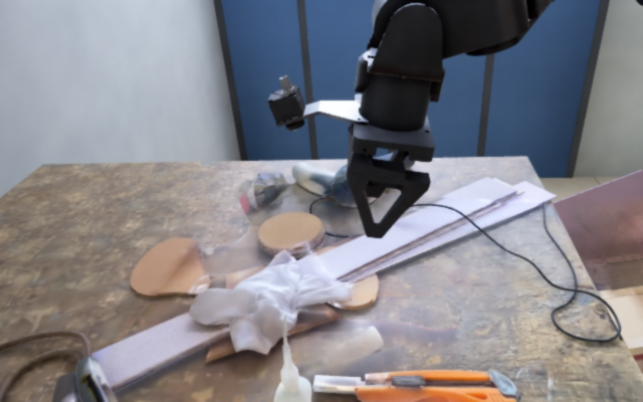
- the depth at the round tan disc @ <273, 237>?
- approximately 71.1 cm
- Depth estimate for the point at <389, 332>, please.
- approximately 56.4 cm
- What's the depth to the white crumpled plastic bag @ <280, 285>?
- approximately 61.1 cm
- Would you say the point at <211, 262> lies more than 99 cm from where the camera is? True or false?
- false
